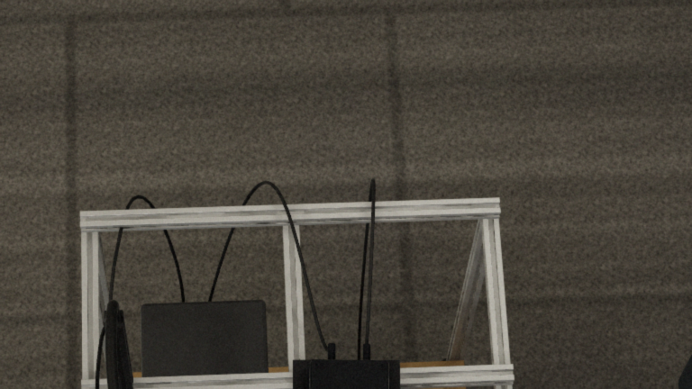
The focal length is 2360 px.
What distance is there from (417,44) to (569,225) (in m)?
0.38

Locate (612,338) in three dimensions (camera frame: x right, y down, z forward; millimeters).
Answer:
(397, 214, 3519)

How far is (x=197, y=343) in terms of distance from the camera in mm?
2994

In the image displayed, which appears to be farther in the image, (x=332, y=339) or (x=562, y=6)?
(x=562, y=6)

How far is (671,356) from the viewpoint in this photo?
3.51 m

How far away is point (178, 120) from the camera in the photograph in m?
3.63

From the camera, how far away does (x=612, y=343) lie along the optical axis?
11.534 feet

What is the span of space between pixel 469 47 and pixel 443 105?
110mm

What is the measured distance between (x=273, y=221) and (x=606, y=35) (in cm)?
107.0

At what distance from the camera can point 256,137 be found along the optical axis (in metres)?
3.63

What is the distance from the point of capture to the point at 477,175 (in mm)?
3614

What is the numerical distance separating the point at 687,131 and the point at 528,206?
0.28m

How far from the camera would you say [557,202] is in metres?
3.60

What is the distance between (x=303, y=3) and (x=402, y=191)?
354 mm

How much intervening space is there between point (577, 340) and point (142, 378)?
981mm

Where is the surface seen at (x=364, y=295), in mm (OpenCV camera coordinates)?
(28, 152, 3531)

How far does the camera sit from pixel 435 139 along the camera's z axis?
143.11 inches

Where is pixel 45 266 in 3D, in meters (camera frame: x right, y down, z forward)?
(-0.449, 0.107, 3.532)

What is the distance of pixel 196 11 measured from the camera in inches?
145.90
